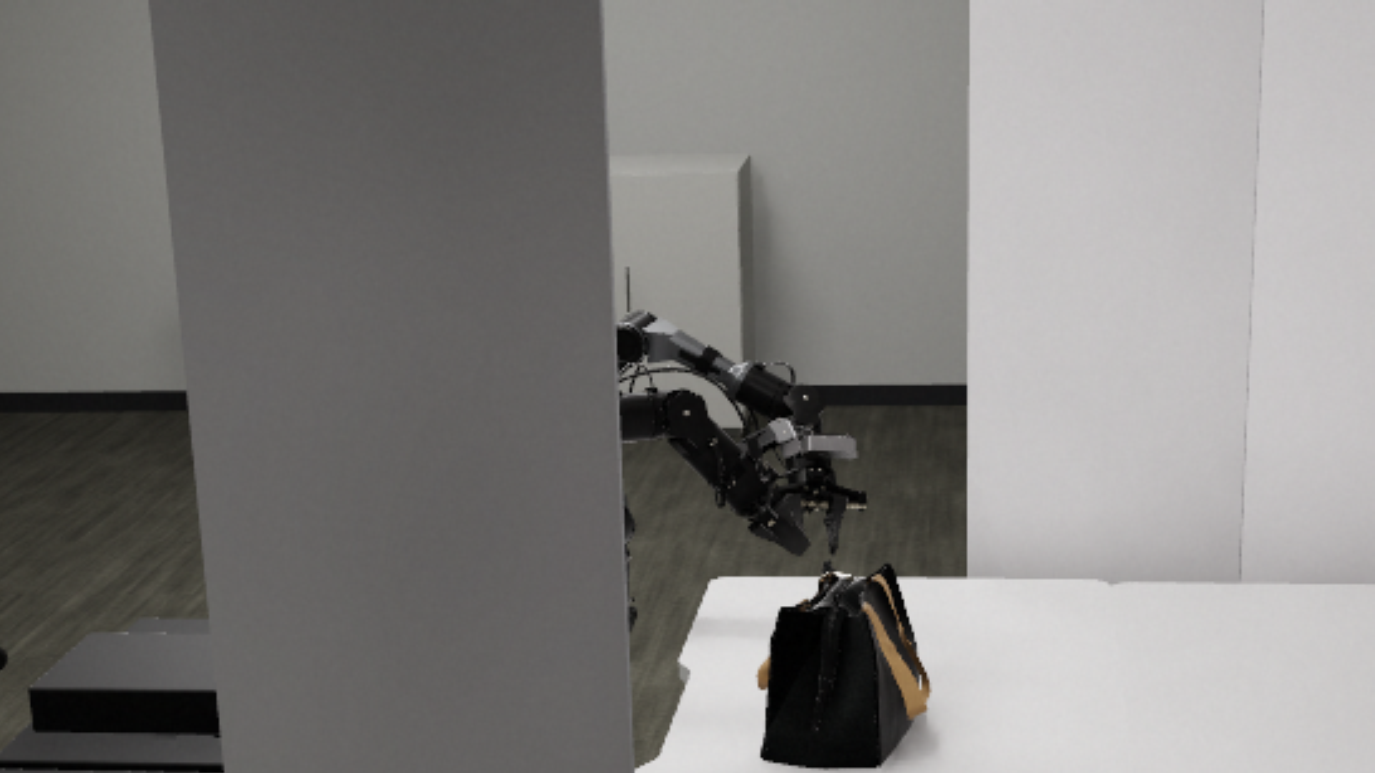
The black bag is approximately 0.21 m in width.
Seen from the camera, the black bag lies at a depth of 2.89 m.
